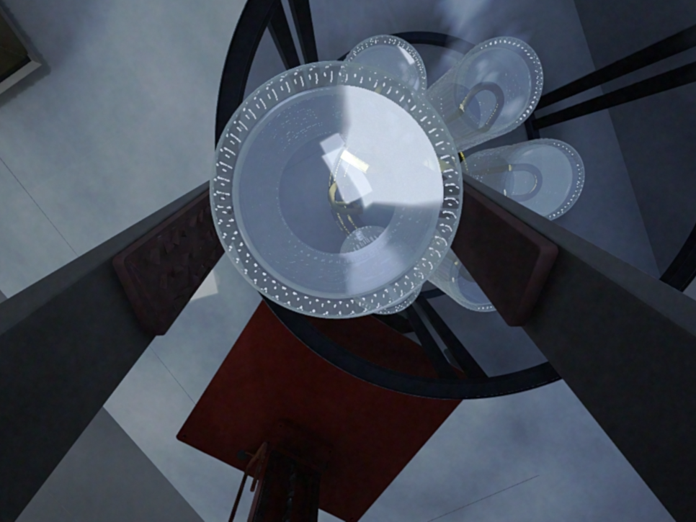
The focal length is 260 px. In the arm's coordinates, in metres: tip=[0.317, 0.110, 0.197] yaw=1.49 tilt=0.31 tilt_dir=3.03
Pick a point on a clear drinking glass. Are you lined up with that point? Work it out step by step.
Clear drinking glass: pixel (496, 66)
Where the gripper would land: (338, 192)
Error right in the image ≈ 0.126 m
Error up in the image ≈ 0.093 m
Image right, in the arm's axes = (cos(yaw), sin(yaw)) = (cos(1.49), sin(1.49)) = (0.081, 0.997)
Image up, in the arm's axes = (-sin(yaw), cos(yaw)) = (-0.997, 0.081)
Move = error right × image right + error up × image up = 0.126 × (0.081, 0.997) + 0.093 × (-0.997, 0.081) = (-0.083, 0.133) m
Goal = tip + move = (0.317, 0.110) + (-0.083, 0.133) = (0.234, 0.243) m
Length of the move = √((-0.083)² + 0.133²) = 0.157 m
Lined up (within 0.02 m)? 0.157 ≥ 0.02, so no
